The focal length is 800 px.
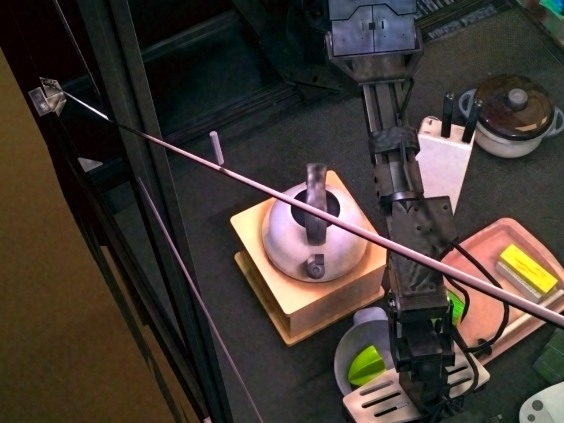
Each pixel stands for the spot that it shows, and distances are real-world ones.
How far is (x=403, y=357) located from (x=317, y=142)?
501 millimetres

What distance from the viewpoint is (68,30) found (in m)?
0.40

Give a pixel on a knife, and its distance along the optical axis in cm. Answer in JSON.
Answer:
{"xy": [470, 125], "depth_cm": 100.6}

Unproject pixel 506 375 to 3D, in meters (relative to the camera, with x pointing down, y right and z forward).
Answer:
(0.204, 0.280, 1.004)

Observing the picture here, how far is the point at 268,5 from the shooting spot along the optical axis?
1275 millimetres

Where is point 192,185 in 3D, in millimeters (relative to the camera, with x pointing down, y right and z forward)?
(-37, -128, 1153)

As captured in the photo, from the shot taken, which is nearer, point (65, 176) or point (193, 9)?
point (193, 9)

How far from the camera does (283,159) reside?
1173mm

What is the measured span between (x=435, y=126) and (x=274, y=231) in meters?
0.28

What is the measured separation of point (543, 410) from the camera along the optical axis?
94.8 centimetres

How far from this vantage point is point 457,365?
0.83 m

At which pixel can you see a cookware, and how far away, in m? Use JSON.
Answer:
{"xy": [520, 120], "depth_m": 1.113}

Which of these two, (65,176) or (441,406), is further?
(65,176)

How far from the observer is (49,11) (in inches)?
43.96

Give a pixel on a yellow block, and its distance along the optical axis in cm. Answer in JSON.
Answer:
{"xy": [510, 257], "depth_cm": 104.5}

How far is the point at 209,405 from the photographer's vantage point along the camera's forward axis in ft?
2.53

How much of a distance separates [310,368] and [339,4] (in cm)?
44.9

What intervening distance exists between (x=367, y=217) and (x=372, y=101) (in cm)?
31.8

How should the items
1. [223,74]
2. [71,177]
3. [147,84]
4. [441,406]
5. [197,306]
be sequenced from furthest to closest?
[223,74], [71,177], [441,406], [197,306], [147,84]

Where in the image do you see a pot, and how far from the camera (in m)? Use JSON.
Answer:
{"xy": [502, 149], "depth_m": 1.141}

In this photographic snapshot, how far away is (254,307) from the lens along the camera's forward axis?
41.57 inches
